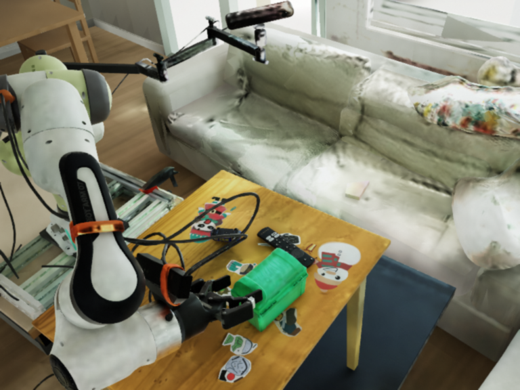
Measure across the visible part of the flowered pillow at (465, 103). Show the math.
Actual span ≈ 20.1 cm
Edges: (461, 131), (469, 82)
Span in pixels = √((469 − 461)² + (131 − 82)²) = 50 px
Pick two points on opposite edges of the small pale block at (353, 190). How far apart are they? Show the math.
Actual span ≈ 8.2 cm
Edges: (345, 190), (365, 190)
Span in pixels = 365 − 345 = 20 px
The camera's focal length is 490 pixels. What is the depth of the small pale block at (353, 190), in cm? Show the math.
Depth = focal length × actual span / span in pixels = 490 × 8.2 / 20 = 200.9 cm
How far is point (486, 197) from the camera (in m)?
1.673
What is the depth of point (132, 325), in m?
0.728
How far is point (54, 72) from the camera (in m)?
0.878
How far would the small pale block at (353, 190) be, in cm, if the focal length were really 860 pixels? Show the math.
Depth = focal length × actual span / span in pixels = 860 × 8.2 / 20 = 352.6 cm
